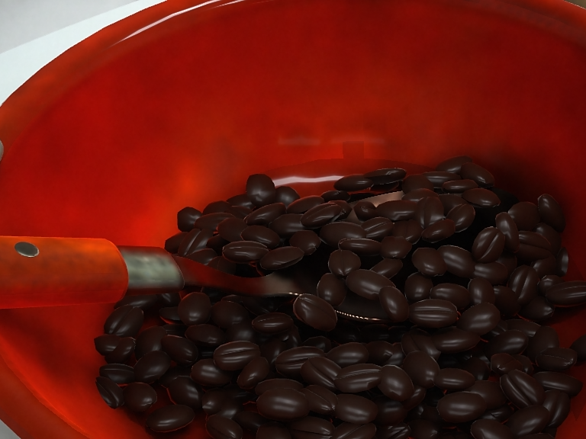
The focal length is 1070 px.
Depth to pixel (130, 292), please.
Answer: 20.8 cm
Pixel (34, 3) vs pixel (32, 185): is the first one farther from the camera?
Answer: Yes
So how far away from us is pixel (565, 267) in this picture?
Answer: 25.4 cm
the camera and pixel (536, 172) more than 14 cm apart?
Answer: Yes
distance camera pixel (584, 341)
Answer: 23.4 cm
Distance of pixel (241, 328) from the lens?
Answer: 24.1 cm
